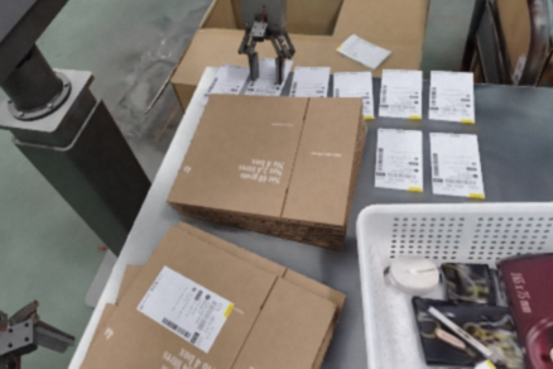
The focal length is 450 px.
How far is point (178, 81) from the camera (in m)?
1.343
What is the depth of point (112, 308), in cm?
71.0
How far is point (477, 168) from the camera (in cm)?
76.0
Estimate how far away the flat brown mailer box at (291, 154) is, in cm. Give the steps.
True size ≈ 29.8 cm
Edges: (190, 140), (353, 163)
Apparent size = sqrt((353 - 190)^2 + (163 - 140)^2) = 165 px
Distance = focal length * true size / apparent size = 450 * 29.8 / 165 = 81.3 cm
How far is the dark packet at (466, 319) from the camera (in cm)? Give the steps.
True size ≈ 12.4 cm
Edges: (418, 331), (508, 310)
Apparent size = sqrt((508 - 418)^2 + (331 - 310)^2) = 92 px
Distance = focal length * true size / apparent size = 450 * 12.4 / 92 = 60.7 cm
